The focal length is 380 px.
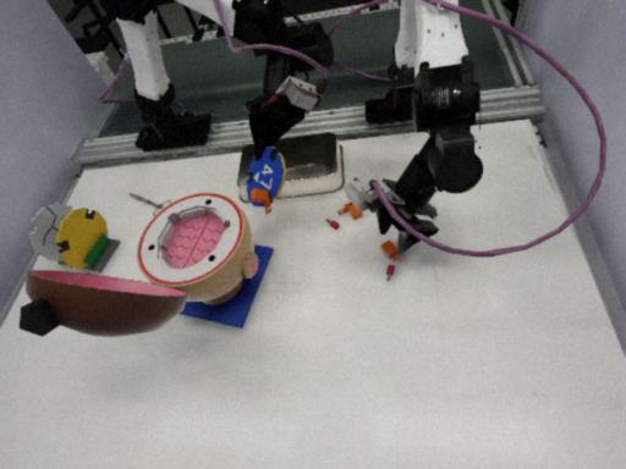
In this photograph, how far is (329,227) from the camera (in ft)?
2.506

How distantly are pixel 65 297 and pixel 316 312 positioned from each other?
0.385 m

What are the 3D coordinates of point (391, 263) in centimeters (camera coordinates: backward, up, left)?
(-69.2, -5.3, -14.4)

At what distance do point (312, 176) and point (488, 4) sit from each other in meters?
0.783

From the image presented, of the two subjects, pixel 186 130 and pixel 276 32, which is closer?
pixel 276 32

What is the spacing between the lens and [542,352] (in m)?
0.561

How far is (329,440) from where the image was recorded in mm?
548

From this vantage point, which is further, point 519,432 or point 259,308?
point 259,308

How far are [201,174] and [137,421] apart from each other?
21.76 inches

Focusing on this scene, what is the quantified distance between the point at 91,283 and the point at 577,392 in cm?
70.2

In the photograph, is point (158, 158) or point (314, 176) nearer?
point (314, 176)

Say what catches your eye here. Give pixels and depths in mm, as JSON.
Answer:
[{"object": "blue disc", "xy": [263, 171], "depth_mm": 706}, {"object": "rack", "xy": [100, 250], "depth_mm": 820}]

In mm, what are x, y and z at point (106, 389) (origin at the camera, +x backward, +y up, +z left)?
(-658, -269, 359)

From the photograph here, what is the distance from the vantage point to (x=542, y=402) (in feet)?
1.723

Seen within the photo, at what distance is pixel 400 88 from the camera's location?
2.734 ft

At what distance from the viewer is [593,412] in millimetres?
508

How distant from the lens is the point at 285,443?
55.7cm

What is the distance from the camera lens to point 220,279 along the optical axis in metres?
0.584
